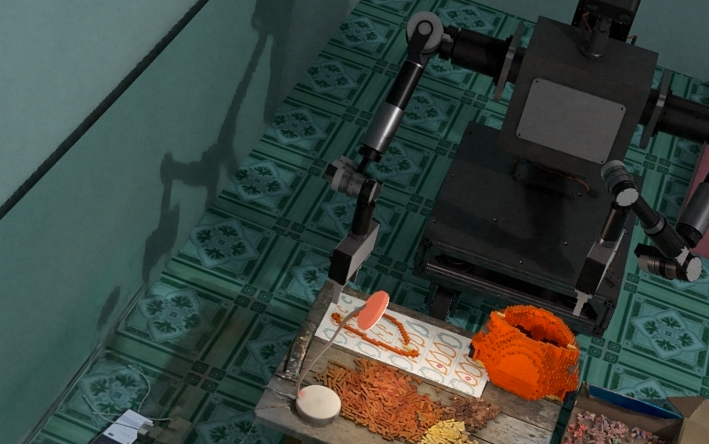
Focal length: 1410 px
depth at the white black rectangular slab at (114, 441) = 11 ft.
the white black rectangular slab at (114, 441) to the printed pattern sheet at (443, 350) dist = 3 ft.
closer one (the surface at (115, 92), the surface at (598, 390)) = The surface at (115, 92).
